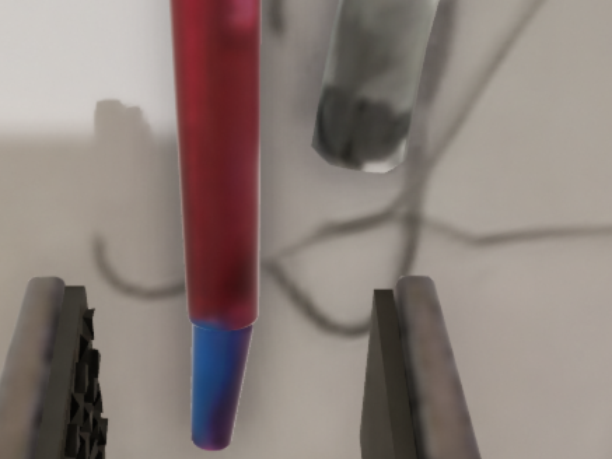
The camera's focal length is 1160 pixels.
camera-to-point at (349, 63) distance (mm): 153
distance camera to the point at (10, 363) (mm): 112
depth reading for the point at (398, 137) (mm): 156
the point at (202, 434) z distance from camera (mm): 164
